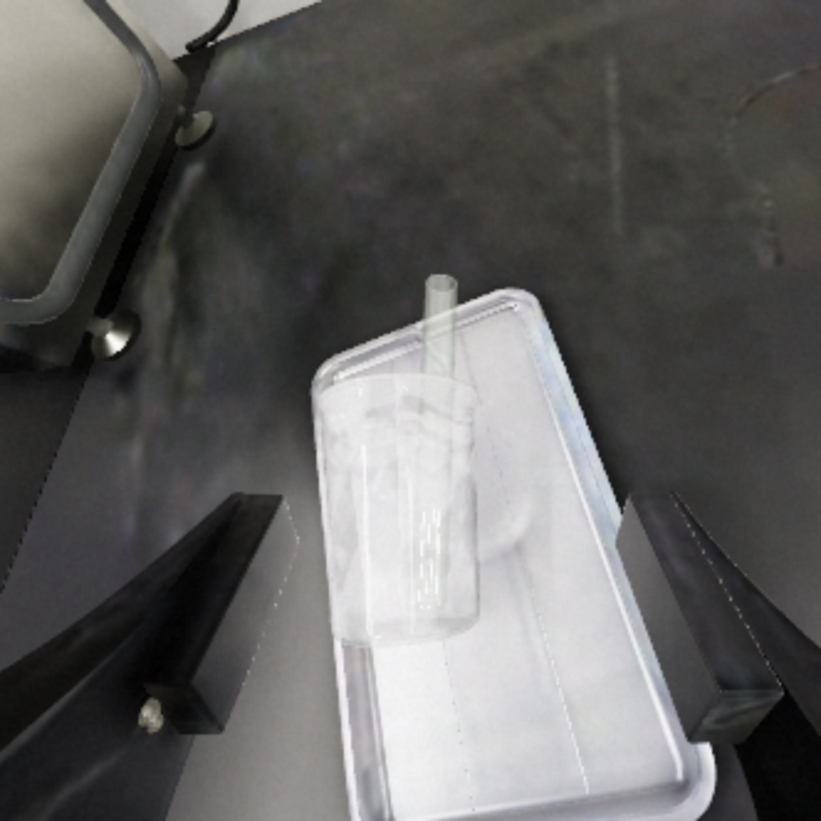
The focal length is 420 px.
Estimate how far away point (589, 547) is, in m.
0.198
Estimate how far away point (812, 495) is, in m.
0.181
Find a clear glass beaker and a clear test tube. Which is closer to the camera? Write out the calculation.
Clear glass beaker: pixel (374, 582), depth ~ 15.6 cm
Clear test tube: pixel (438, 290), depth ~ 23.8 cm
Compare the depths: 15.6 < 23.8
Answer: clear glass beaker
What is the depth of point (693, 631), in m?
0.074
